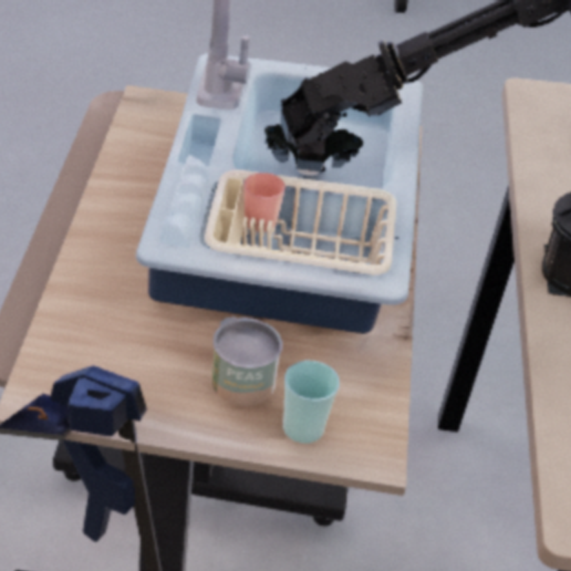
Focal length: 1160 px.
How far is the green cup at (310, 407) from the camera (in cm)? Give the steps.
Actual size ≈ 7.7 cm
Edge pixels: (309, 443), (312, 361)
Size in pixels = √((312 − 309)² + (443 − 361)²) = 82 px
Distance = focal length × actual size ÷ size in pixels = 1160 × 7.7 ÷ 82 = 108.9 cm
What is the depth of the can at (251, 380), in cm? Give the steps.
Actual size ≈ 6.1 cm
Edge pixels: (212, 375), (275, 384)
Size in pixels = √((275 − 212)² + (384 − 375)²) = 64 px
Distance = focal length × actual size ÷ size in pixels = 1160 × 6.1 ÷ 64 = 110.6 cm
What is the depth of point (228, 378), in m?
1.099
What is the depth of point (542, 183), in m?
1.423
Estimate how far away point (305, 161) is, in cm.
121.1
